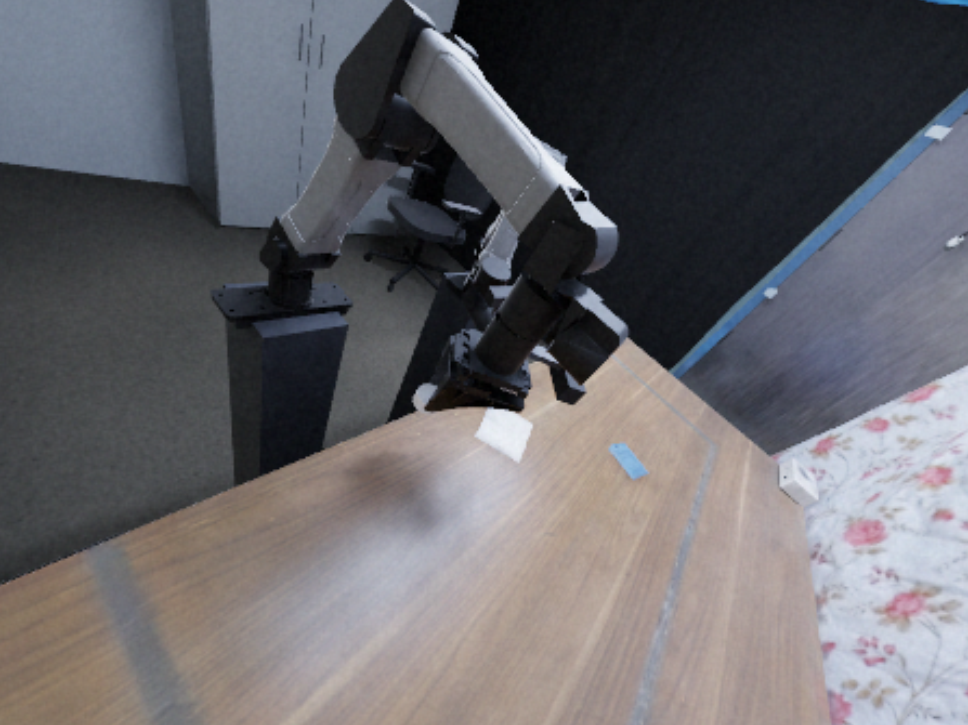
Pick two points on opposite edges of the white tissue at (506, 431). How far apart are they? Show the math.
Physical size: about 8.8 cm
Endpoints: (483, 420), (526, 442)
Size in pixels = sqrt((526 - 483)^2 + (442 - 420)^2) = 48 px
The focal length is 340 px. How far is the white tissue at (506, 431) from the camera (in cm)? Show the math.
Depth = focal length * physical size / size in pixels = 340 * 8.8 / 48 = 62.3 cm
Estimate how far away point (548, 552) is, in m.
0.482
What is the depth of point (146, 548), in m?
0.306
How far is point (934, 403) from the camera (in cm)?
86.3
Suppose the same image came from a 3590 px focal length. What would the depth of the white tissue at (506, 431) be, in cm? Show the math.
Depth = focal length * physical size / size in pixels = 3590 * 8.8 / 48 = 658.2 cm
